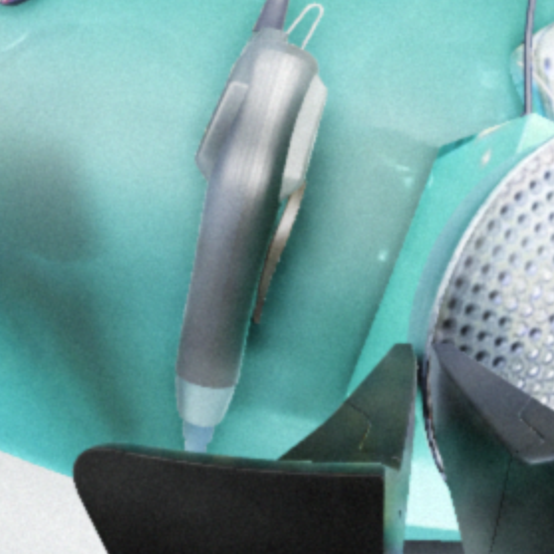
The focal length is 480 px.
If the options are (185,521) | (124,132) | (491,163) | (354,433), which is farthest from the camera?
(124,132)

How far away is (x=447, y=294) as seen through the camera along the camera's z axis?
0.106m

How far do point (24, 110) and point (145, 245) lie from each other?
4.07 inches

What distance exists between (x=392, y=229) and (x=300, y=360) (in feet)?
0.275

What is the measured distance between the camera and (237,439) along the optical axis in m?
0.261

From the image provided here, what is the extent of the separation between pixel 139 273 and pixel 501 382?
203mm

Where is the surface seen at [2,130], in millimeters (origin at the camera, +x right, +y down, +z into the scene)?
(-158, -74, 235)

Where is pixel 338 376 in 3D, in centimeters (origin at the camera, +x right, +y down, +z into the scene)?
(3.2, 5.3, 25.4)

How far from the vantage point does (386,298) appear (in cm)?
23.4

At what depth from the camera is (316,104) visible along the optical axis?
206 mm

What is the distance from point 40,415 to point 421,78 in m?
0.290

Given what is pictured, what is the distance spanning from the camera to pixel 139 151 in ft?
0.773

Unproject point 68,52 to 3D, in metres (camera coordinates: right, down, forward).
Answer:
(-0.119, -0.114, 0.227)

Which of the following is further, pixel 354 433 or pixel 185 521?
pixel 354 433

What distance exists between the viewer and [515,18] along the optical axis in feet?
0.716

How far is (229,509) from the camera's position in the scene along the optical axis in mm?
38

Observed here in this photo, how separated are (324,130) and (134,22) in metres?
0.119

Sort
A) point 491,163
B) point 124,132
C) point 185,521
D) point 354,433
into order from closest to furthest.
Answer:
point 185,521
point 354,433
point 491,163
point 124,132

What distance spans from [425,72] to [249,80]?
9.7cm

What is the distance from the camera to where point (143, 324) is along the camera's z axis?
0.251 meters

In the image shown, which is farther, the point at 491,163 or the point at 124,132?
the point at 124,132

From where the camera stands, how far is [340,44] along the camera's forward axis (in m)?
0.224
